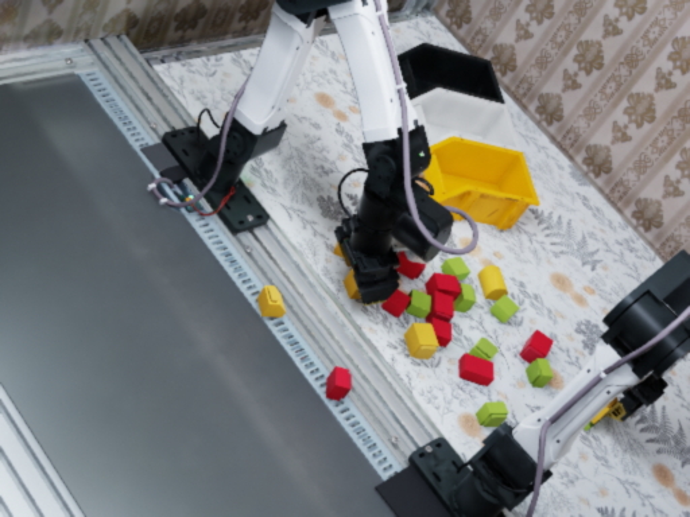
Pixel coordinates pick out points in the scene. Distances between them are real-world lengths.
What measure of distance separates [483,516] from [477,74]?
94.2 centimetres

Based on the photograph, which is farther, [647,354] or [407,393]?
[407,393]

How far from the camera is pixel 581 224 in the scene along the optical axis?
2.028 m

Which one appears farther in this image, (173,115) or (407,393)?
(173,115)

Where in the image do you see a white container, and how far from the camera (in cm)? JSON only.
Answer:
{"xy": [453, 119], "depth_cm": 202.0}

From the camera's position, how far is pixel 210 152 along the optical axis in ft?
5.319

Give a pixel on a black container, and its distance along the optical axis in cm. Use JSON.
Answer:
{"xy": [477, 78], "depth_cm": 211.4}

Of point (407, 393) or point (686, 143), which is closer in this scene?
point (407, 393)

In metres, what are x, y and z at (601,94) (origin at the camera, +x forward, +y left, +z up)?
(2.109, -0.477, 0.304)

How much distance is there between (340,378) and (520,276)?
47.8 cm

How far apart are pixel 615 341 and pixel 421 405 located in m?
0.368

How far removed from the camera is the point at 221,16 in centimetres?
196.1

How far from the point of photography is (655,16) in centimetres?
199.4

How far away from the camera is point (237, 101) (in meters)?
1.554

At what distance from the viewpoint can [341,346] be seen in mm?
1604

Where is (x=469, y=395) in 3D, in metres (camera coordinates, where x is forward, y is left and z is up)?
(1.636, -0.180, -0.197)

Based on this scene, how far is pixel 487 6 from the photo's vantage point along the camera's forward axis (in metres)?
2.239

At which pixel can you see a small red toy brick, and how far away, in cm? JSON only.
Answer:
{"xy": [337, 389], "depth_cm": 150.4}

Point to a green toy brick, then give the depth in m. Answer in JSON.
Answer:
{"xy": [489, 352], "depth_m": 1.676}

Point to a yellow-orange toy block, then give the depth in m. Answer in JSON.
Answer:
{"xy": [493, 282], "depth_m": 1.778}

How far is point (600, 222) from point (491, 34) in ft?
1.509

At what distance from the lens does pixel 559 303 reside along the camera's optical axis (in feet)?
6.094
